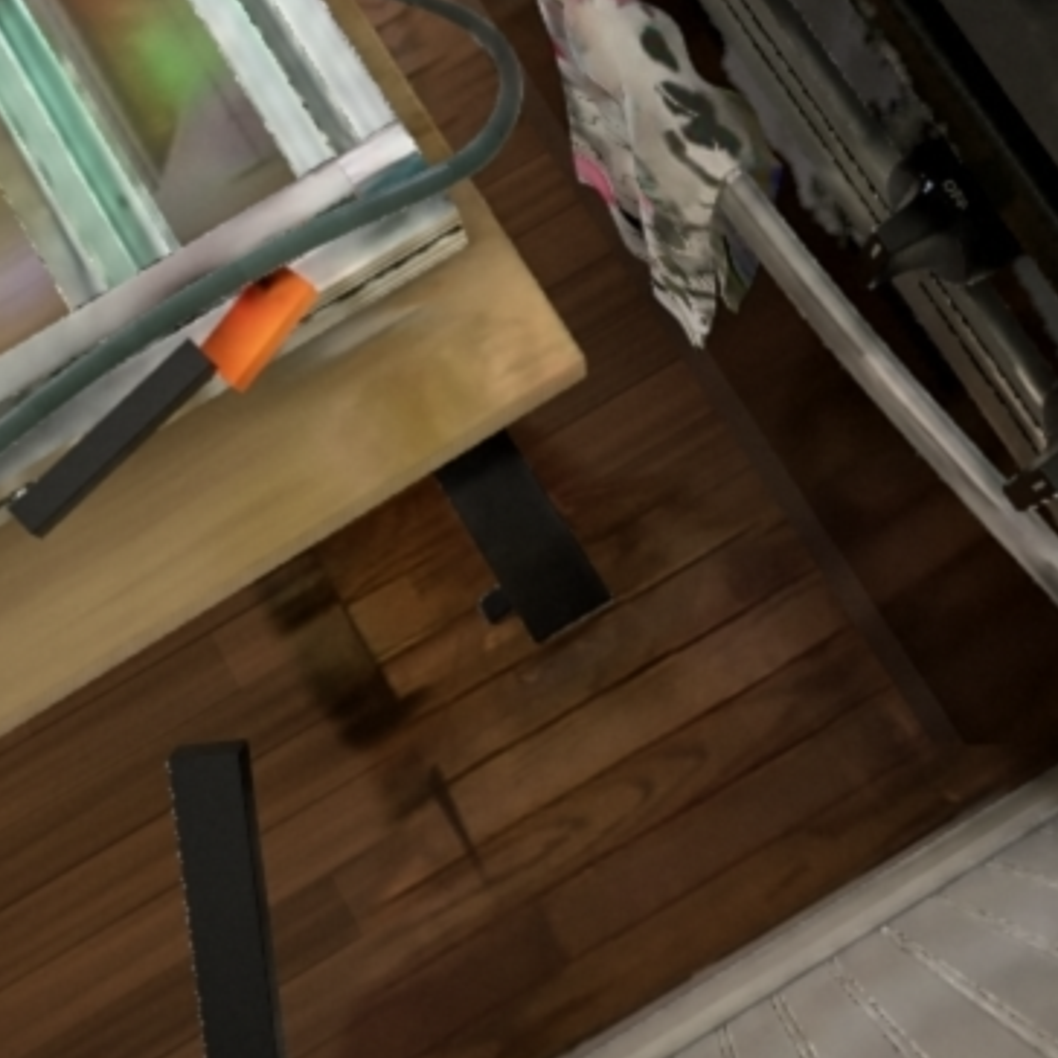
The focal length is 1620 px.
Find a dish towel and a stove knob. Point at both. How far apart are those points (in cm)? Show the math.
Dish towel: at (675, 129), depth ≈ 64.4 cm
Stove knob: at (951, 207), depth ≈ 54.4 cm
Difference across the image ≈ 9.8 cm
Depth difference = 64.4 - 54.4 = 10.0 cm
Distance = √(difference across the image² + depth difference²) = √(9.8² + 10.0²) = 14.0 cm
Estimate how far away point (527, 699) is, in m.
1.365
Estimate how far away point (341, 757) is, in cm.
136.1
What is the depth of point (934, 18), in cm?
50.8
